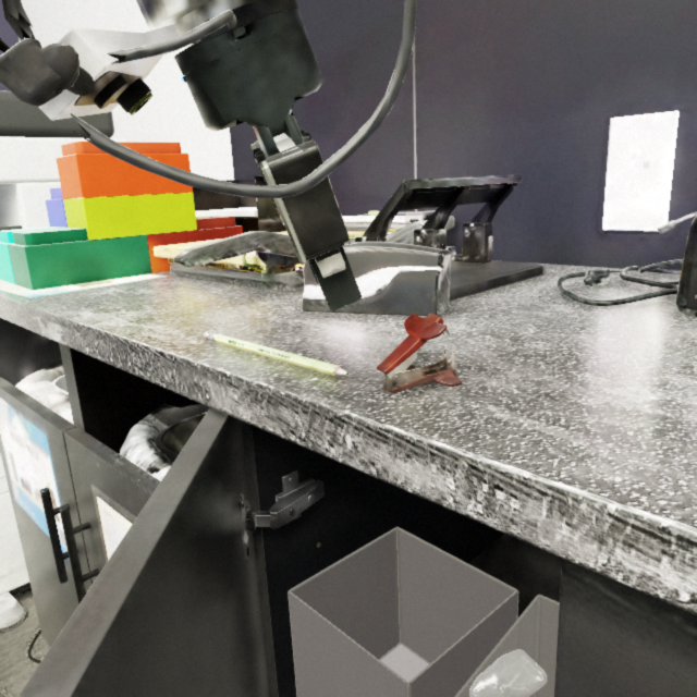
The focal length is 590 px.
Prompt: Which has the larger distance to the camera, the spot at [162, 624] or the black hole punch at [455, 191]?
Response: black hole punch at [455, 191]

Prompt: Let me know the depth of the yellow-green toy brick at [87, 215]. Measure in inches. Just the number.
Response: 36.1

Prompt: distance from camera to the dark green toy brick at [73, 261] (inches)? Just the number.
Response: 36.0

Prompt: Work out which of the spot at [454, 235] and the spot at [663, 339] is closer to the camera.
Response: spot at [663, 339]

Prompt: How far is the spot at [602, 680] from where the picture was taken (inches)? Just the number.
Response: 11.0

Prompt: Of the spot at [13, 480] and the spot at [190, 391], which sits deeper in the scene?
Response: spot at [13, 480]

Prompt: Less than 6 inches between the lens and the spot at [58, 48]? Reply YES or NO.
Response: NO

